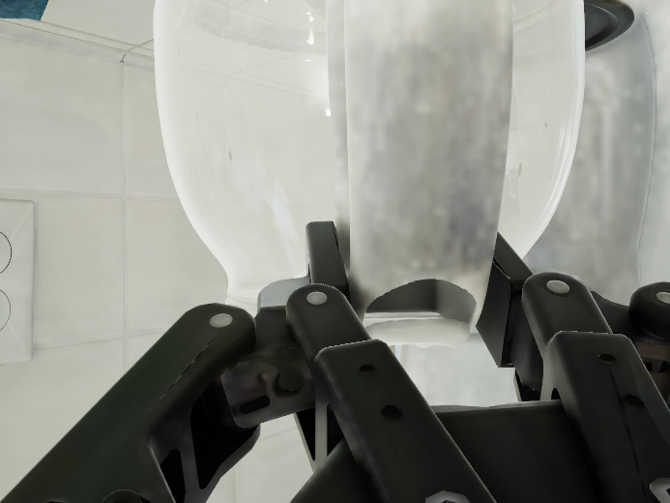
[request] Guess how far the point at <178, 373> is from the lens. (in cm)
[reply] 10.3 centimetres
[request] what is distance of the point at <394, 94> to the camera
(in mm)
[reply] 113 millimetres
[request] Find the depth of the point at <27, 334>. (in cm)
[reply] 44.9 centimetres
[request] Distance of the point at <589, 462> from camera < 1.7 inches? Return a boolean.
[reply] false
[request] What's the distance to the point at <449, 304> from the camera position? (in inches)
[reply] 6.6 inches
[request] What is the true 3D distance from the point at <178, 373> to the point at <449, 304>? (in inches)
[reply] 3.3 inches
